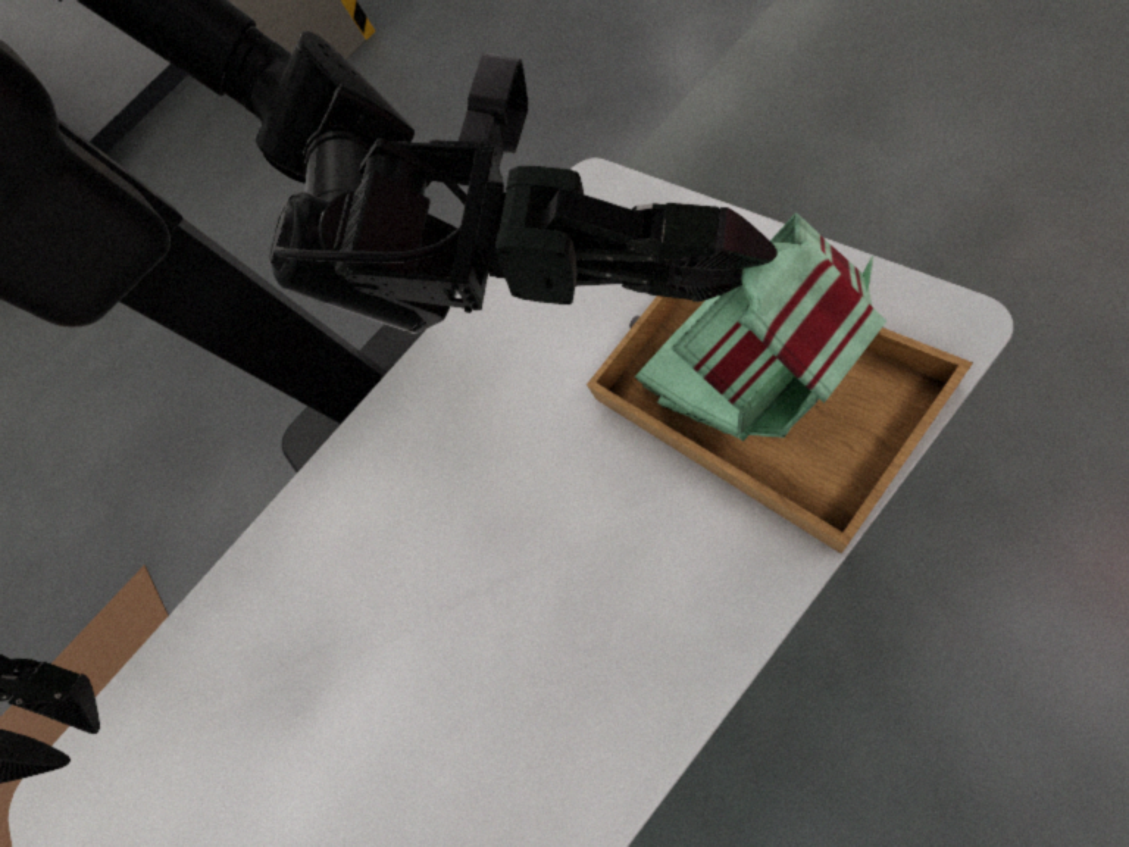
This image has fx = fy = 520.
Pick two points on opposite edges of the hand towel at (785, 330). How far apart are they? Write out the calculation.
True size ≈ 19.3 cm
Opposite edges: (696, 420), (852, 264)
Apparent size = √((852 - 696)² + (420 - 264)²) = 221 px
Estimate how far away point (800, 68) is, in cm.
177.5
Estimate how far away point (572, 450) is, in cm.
60.3
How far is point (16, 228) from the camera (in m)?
0.542
